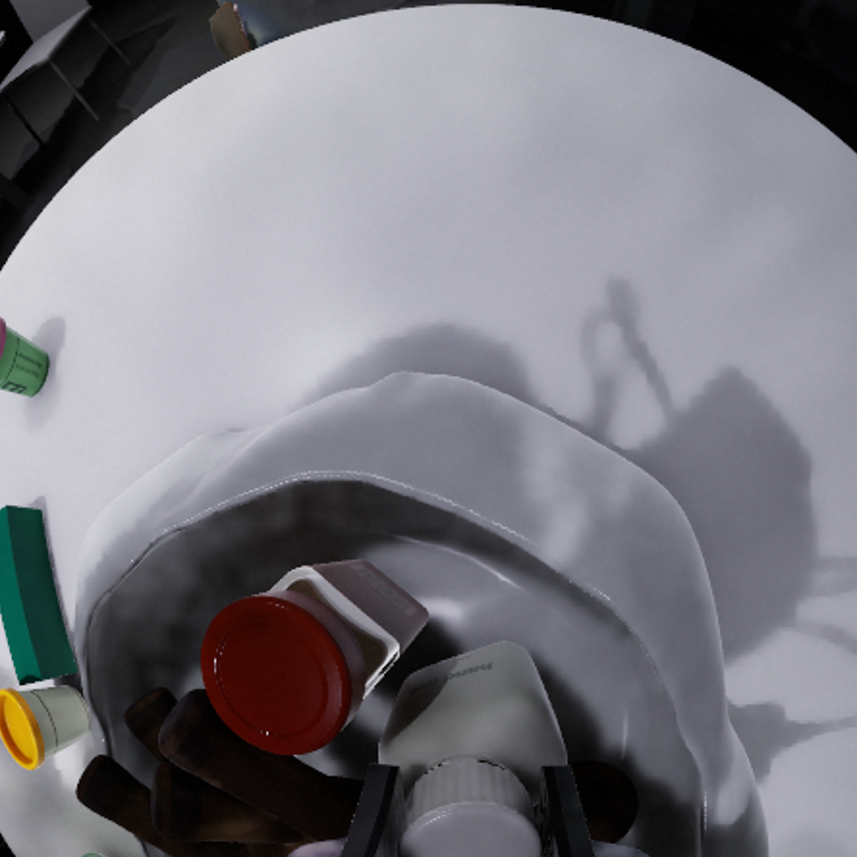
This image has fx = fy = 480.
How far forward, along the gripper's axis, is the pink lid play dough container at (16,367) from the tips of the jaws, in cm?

12.6

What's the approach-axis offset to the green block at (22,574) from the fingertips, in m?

0.095

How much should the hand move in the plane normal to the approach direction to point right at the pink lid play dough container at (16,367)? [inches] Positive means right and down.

[-12.1, -5.1]

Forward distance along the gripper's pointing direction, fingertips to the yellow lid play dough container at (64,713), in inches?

3.0

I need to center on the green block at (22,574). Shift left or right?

left

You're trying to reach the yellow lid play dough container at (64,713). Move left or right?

left

